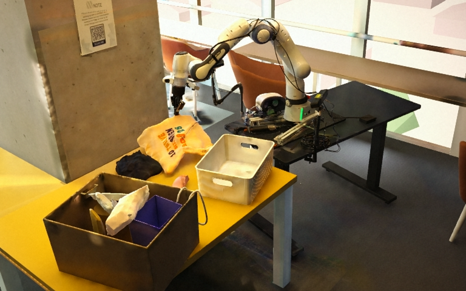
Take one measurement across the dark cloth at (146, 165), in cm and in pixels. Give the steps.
True size ≈ 22.8 cm
Opposite edges: (119, 160), (162, 169)
Size in the image = √((162 − 119)² + (169 − 160)²) = 44 px
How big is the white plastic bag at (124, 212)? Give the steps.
True size ≈ 23.0 cm
Opposite edges: (109, 234), (142, 187)
Size in the image = √((142 − 109)² + (234 − 187)²) = 57 px
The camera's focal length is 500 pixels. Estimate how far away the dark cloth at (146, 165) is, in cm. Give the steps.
Depth = focal length × true size ÷ size in the image = 500 × 22.8 ÷ 44 = 259.1 cm
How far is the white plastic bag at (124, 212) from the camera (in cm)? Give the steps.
Depth = focal length × true size ÷ size in the image = 500 × 23.0 ÷ 57 = 201.8 cm
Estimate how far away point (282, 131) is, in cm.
302.7
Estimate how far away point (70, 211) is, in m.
2.035
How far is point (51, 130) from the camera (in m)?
2.500
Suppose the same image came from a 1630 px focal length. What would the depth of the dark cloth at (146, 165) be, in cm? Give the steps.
Depth = focal length × true size ÷ size in the image = 1630 × 22.8 ÷ 44 = 844.6 cm
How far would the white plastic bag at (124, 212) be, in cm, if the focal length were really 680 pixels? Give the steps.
Depth = focal length × true size ÷ size in the image = 680 × 23.0 ÷ 57 = 274.4 cm
